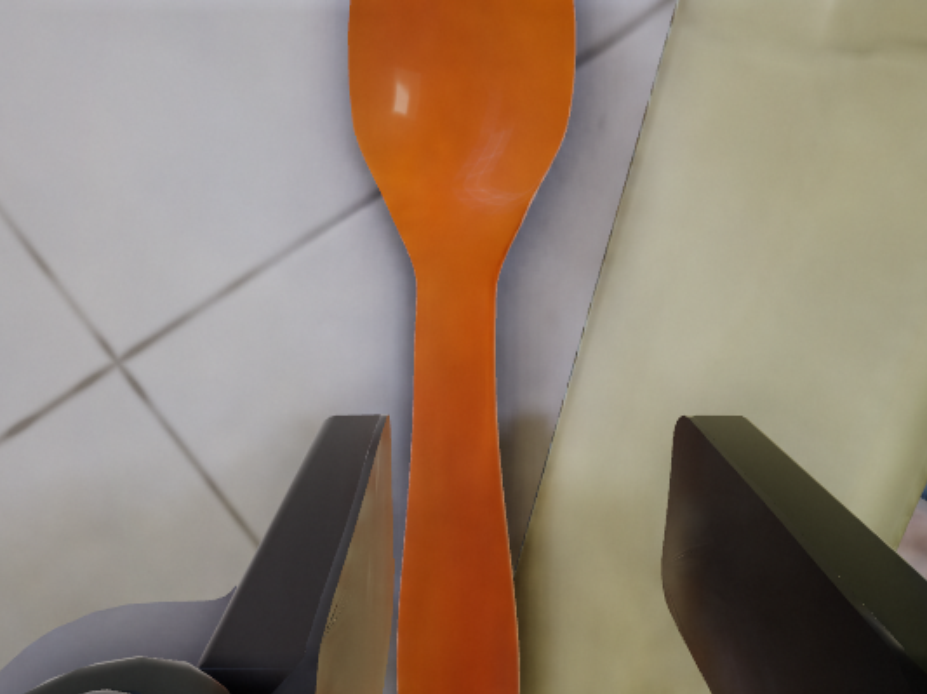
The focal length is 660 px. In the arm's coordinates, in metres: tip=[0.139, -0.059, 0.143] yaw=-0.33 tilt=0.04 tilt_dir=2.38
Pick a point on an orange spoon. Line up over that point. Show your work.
Orange spoon: pixel (442, 140)
Spot straight below the gripper: (513, 378)
Gap right in the image ≈ -0.011 m
Gap up in the image ≈ 0.038 m
Image right, in the arm's axes = (cos(yaw), sin(yaw)) = (cos(-0.33), sin(-0.33)) = (0.946, -0.324)
Image up, in the arm's axes = (-sin(yaw), cos(yaw)) = (0.324, 0.946)
Move = gap right × image right + gap up × image up = -0.011 × (0.946, -0.324) + 0.038 × (0.324, 0.946) = (0.002, 0.040) m
Target = tip + move = (0.139, -0.059) + (0.002, 0.040) = (0.141, -0.019) m
Length of the move = √(0.002² + 0.040²) = 0.040 m
Lined up already (within 0.02 m)? 0.040 ≥ 0.02, so no
